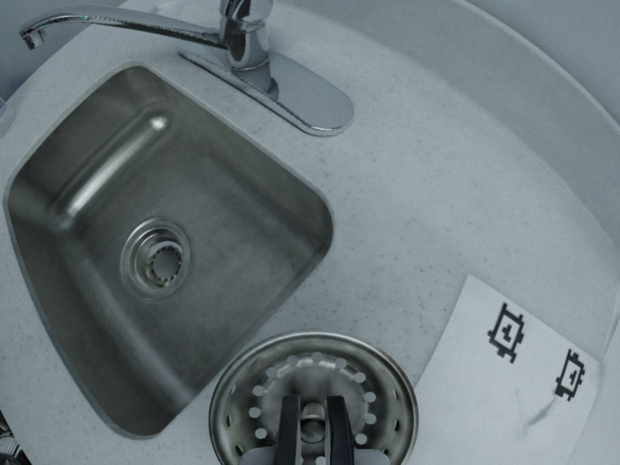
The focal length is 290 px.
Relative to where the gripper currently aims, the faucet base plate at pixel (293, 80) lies 0.02 metres left and 0.18 metres up.
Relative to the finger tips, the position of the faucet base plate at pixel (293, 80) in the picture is higher.
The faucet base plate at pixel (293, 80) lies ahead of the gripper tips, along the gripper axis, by 0.18 metres.
